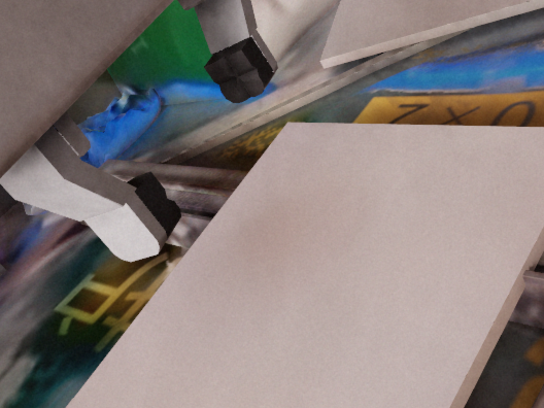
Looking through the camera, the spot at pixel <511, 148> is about 15.2 inches away.
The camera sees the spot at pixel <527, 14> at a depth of 24.3 inches.
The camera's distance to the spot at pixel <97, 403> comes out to 16.4 inches.
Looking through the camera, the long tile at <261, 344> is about 15.0 inches away.
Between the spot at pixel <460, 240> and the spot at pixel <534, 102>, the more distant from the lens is the spot at pixel <534, 102>.
